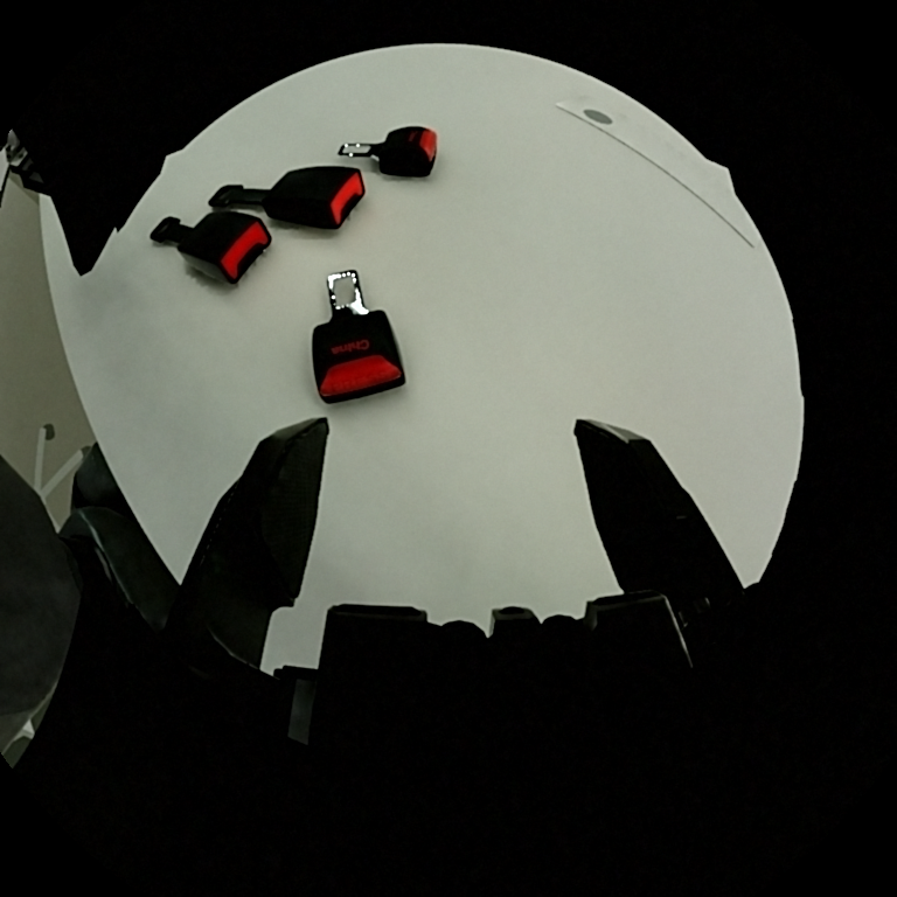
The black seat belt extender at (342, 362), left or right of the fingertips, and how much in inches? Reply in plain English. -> From here, 2.2 inches to the left.
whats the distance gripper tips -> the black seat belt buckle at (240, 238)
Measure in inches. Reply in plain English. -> It measures 9.1 inches.
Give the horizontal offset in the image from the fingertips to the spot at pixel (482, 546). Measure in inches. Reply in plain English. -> I'd say 0.7 inches to the right.
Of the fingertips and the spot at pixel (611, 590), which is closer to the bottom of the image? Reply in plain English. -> The spot at pixel (611, 590) is nearer the bottom of the image than the fingertips.
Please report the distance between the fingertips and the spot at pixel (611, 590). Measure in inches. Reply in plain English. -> Around 6.5 inches to the spot at pixel (611, 590).
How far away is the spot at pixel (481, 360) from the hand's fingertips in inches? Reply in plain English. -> Distance is 5.1 inches.
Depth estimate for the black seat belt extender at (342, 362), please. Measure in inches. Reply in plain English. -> Approximately 7.6 inches.
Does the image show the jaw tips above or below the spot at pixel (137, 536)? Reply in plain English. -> In the image, the jaw tips are above the spot at pixel (137, 536).
